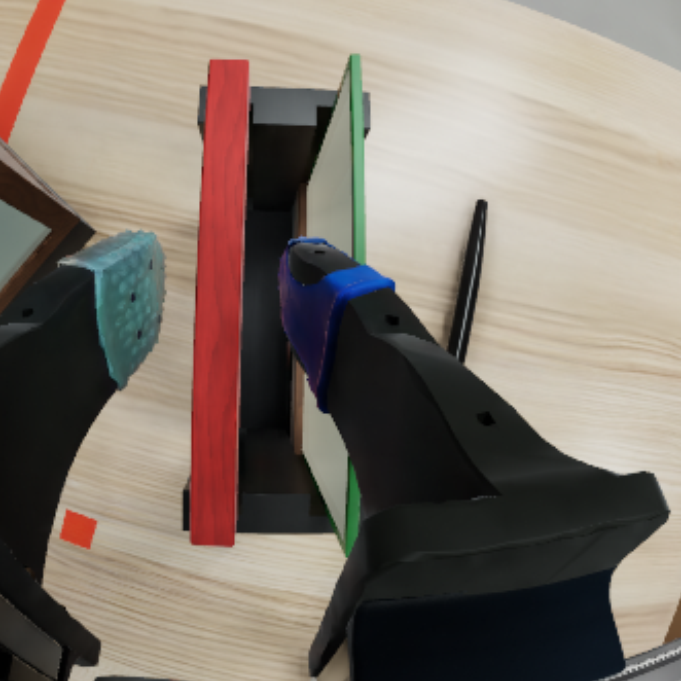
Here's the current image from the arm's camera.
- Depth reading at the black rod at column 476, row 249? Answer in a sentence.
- It's about 30.4 centimeters away.
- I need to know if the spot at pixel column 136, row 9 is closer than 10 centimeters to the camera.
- No.
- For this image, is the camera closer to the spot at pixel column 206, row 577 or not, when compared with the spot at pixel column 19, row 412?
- No.
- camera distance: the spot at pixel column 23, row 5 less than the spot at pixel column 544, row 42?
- Yes.
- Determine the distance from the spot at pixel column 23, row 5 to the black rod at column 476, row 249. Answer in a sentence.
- I get 33.2 centimeters.
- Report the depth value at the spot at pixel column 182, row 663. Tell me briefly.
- 29.1 centimeters or so.
